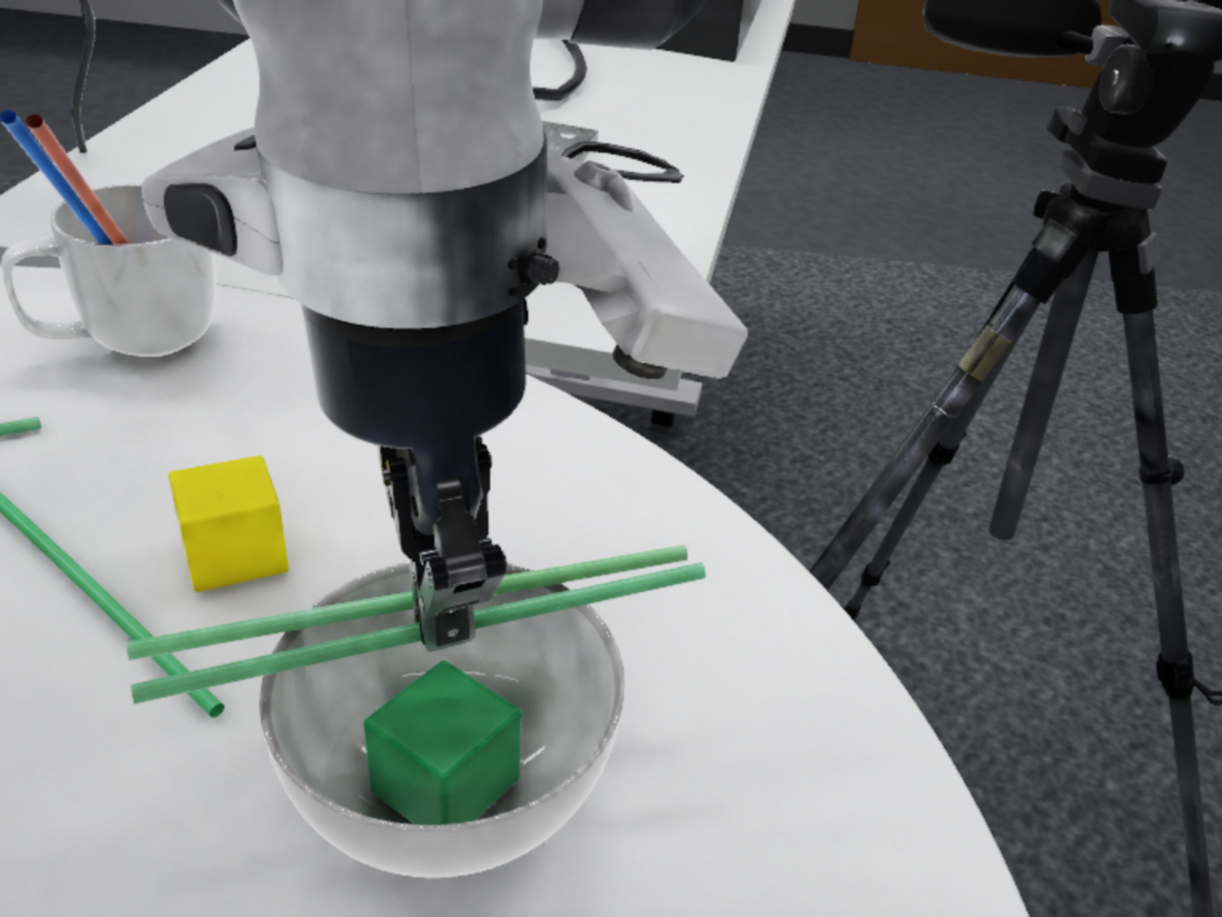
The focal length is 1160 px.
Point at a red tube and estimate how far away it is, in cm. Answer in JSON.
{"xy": [115, 236], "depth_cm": 71.8}
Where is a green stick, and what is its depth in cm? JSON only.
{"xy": [155, 690], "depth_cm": 45.8}
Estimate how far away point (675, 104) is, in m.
1.321
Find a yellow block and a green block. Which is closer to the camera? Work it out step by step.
Yellow block: at (210, 515), depth ≈ 60.9 cm
Green block: at (468, 757), depth ≈ 49.6 cm
Depths: 49.6 < 60.9
Answer: green block
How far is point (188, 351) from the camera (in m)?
0.812
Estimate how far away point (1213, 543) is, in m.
2.005
